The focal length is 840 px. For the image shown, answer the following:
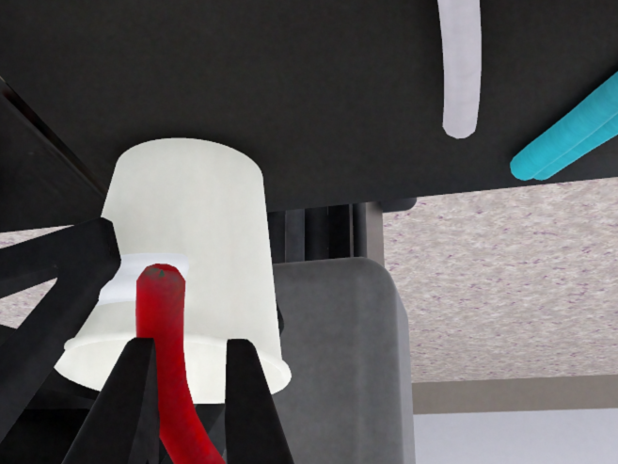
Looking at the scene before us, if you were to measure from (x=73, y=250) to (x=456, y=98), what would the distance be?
0.091 metres

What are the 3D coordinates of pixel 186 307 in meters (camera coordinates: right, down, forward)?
(-0.027, 0.016, 0.182)

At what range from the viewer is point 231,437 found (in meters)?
0.089

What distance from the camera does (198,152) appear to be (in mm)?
205

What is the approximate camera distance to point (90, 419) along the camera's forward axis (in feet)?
0.298

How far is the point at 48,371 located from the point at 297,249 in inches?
16.70

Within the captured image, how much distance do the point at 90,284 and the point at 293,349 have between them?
0.279 metres

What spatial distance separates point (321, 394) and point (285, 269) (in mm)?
76

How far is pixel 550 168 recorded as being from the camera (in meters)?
0.210

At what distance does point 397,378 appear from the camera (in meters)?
0.450

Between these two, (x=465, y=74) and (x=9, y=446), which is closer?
(x=465, y=74)

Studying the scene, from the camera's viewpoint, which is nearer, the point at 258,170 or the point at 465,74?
the point at 465,74

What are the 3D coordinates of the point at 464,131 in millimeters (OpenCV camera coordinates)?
(32, -21, 176)

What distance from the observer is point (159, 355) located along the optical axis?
4.34 inches

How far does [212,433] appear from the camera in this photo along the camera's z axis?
227 mm

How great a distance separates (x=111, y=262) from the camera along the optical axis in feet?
0.595

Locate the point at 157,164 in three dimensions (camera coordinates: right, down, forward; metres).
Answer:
(-0.037, -0.017, 0.203)

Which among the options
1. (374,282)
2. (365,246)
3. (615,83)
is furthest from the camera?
(365,246)

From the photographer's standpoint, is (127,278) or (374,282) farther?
(374,282)

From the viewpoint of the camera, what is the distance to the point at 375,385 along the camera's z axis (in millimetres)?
438

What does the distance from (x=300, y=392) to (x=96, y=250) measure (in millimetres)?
274

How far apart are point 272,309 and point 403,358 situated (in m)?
0.285

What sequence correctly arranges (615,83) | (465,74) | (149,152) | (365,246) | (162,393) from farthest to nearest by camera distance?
1. (365,246)
2. (149,152)
3. (615,83)
4. (465,74)
5. (162,393)
